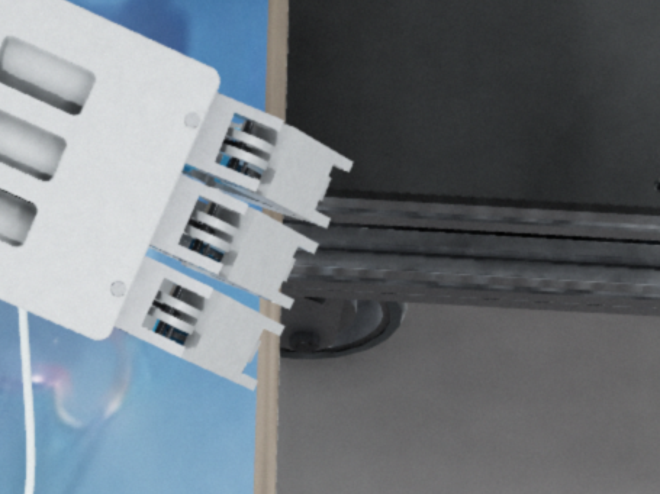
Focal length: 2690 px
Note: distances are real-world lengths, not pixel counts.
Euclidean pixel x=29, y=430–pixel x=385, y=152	0.61 meters.
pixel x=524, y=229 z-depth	1.62 meters.
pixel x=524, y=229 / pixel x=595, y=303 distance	0.11 meters.
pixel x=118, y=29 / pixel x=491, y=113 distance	0.73 meters.
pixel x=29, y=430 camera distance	1.01 meters.
